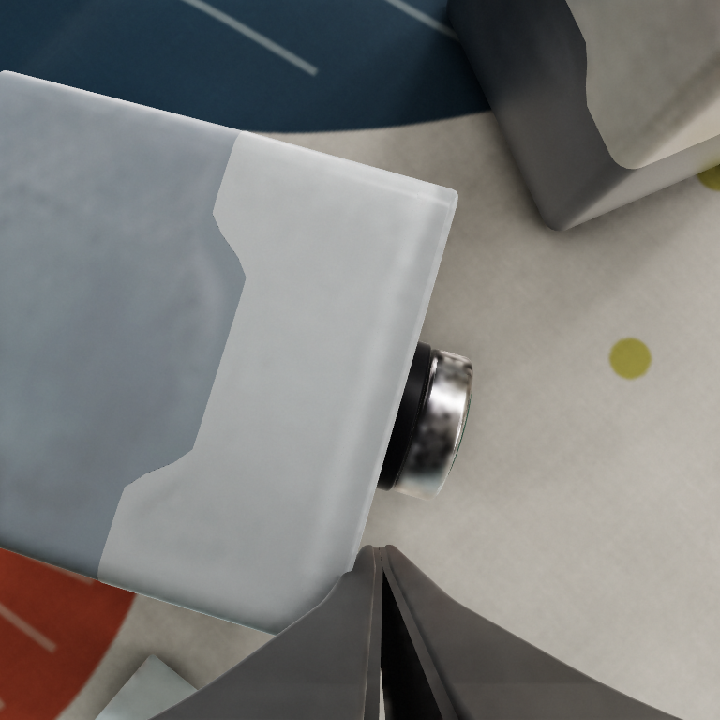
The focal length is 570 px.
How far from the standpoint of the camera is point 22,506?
3.12 inches

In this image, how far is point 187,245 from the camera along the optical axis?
0.082m

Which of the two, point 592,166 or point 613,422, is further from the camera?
point 613,422

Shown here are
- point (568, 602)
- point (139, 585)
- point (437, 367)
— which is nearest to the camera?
point (139, 585)

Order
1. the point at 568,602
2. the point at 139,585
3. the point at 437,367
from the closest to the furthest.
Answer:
the point at 139,585 < the point at 437,367 < the point at 568,602

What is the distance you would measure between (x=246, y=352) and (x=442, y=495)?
0.085 meters

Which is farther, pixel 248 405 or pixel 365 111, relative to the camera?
pixel 365 111

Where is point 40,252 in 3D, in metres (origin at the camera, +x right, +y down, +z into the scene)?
(-0.046, -0.015, 0.082)

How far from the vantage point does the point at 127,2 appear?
0.158 metres

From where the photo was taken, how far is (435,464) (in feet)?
0.325

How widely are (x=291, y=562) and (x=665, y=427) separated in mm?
114

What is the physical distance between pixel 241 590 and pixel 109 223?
55 mm

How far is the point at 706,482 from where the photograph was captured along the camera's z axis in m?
0.148

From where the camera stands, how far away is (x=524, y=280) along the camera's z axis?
0.153m

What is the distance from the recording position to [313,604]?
0.255 ft

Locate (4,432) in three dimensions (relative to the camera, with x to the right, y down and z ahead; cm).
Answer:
(-5.0, 1.0, 8.0)

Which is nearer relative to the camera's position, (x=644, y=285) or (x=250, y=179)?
(x=250, y=179)

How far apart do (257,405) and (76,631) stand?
108 millimetres

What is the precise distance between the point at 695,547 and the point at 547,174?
0.101 meters

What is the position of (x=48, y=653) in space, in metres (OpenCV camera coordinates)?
(-0.079, 0.075, 0.146)

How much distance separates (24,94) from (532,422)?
0.127 m

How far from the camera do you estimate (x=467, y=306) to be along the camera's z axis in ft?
0.499

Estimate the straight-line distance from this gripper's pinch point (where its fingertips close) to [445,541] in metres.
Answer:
0.049

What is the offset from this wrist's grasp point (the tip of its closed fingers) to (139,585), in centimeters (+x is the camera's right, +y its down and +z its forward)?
(-3.3, -0.6, -2.5)

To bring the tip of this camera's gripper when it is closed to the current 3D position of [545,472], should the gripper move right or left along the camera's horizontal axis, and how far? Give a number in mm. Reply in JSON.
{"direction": "right", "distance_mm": 45}

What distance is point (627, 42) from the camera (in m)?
0.093

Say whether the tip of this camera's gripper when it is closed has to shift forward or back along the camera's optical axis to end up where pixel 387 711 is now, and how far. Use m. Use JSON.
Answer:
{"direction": "back", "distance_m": 0.021}
